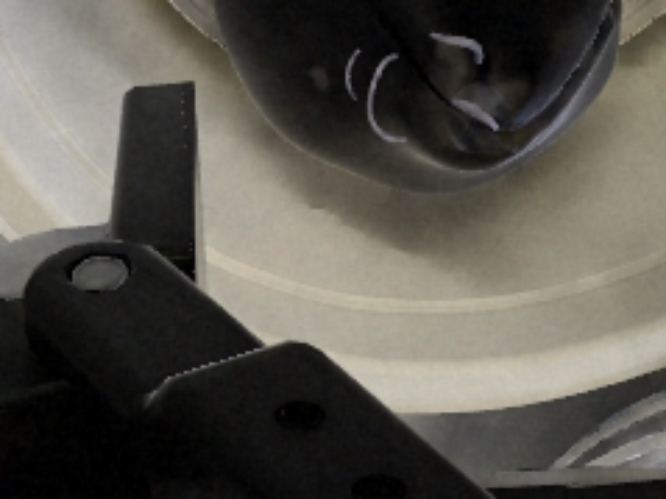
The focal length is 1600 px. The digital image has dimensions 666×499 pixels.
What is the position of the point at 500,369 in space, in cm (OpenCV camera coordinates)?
(2.3, 1.7, 22.1)

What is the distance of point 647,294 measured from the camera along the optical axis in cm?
22.5

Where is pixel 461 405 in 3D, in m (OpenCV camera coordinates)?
(0.018, 0.022, 0.224)

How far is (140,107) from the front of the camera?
0.15 meters

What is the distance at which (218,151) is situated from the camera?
229 mm

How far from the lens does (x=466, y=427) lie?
29.5 centimetres

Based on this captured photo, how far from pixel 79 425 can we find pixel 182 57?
124mm

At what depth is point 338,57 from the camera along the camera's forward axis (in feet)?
0.63

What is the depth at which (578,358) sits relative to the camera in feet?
0.73

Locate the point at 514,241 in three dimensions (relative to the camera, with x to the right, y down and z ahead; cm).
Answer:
(2.6, -0.1, 23.4)

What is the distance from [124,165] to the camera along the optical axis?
0.14 meters

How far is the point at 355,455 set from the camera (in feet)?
0.30

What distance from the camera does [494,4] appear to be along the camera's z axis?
189 mm
